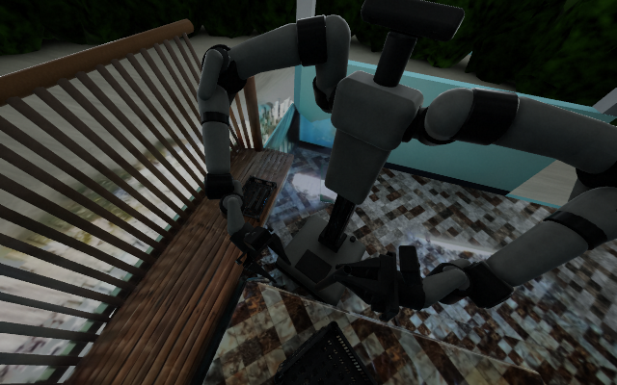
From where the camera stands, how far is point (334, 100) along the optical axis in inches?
20.02

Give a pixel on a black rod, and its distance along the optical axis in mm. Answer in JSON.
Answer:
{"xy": [324, 284], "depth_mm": 408}

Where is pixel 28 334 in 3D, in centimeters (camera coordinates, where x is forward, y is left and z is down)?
(54.1, 76.7, 39.0)

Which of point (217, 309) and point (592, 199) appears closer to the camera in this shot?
point (592, 199)

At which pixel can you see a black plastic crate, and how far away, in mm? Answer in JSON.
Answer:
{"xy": [245, 189], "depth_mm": 1114}

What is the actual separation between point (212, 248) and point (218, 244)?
28 millimetres

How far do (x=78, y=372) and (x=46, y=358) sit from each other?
106 millimetres

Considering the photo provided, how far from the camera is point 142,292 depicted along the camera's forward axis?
0.778 m

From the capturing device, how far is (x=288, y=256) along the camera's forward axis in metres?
1.309

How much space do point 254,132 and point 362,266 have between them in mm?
1106

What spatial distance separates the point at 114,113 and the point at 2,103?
0.728 feet

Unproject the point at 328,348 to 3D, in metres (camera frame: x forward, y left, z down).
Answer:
(0.455, -0.046, 0.362)

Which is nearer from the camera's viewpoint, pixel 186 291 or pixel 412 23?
pixel 412 23

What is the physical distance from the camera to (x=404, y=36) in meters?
0.391

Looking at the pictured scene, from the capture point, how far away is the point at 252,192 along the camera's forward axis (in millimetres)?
1127

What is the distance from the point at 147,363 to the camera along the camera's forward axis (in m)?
0.654

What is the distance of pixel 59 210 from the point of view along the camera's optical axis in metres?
0.576

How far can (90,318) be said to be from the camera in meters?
0.662

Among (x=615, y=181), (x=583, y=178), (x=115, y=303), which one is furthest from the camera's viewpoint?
(x=115, y=303)
